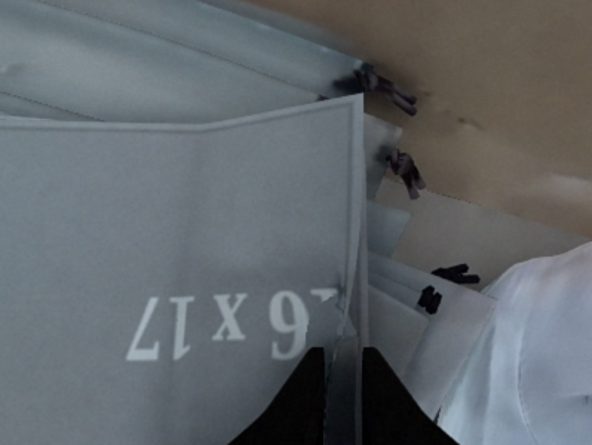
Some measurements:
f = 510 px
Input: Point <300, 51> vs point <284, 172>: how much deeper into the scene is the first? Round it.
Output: 7cm
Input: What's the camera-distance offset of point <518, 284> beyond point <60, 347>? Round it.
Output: 5cm
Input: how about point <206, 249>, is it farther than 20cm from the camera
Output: No
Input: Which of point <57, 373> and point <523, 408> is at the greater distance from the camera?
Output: Point <523, 408>
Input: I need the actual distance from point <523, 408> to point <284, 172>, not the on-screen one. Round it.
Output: 12cm
